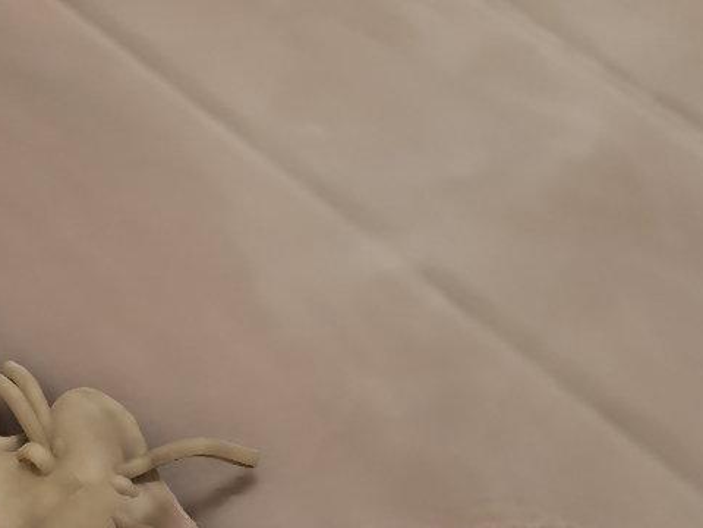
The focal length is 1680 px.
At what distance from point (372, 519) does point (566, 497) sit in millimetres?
34

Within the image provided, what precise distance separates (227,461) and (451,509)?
39 millimetres

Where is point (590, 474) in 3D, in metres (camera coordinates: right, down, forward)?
(0.042, 0.037, 0.292)

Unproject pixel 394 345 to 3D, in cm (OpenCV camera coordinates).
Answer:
(0.8, 1.5, 30.7)

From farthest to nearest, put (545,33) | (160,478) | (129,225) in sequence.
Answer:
(545,33)
(129,225)
(160,478)

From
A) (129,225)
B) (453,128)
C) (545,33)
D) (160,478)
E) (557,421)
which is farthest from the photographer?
(545,33)

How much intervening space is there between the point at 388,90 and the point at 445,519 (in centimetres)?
10.9

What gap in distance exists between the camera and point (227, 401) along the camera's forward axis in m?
0.29

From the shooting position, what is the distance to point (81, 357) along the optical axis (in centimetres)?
29.7

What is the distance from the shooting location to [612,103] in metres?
0.36

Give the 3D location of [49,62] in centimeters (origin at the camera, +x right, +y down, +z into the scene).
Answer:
(-6.3, -4.2, 35.0)

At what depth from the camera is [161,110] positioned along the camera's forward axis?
1.127ft

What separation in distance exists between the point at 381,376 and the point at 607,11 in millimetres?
125

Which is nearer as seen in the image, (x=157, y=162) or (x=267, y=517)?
(x=267, y=517)

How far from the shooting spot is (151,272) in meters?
0.31

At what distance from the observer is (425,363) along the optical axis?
1.001 ft

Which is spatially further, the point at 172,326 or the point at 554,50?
the point at 554,50

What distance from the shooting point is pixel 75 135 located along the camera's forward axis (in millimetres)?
335

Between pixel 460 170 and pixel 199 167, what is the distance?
0.174ft

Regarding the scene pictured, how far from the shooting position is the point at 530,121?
355mm

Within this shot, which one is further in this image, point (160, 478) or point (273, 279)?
point (273, 279)

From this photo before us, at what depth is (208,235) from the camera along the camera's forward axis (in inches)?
12.63

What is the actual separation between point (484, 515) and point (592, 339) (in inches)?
1.87
